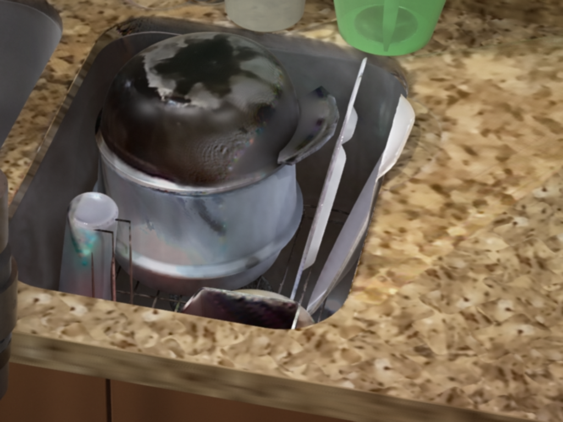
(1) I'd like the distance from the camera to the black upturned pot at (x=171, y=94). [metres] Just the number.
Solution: 2.30
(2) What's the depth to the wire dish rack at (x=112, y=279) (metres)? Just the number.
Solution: 2.36
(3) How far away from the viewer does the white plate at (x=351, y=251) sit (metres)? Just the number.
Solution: 2.23
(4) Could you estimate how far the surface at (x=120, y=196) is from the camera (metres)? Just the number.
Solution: 2.35
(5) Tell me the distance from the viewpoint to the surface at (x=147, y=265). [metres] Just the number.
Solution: 2.37
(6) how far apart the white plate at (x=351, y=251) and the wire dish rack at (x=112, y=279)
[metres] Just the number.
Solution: 0.28
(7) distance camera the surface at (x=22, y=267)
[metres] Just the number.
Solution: 2.28
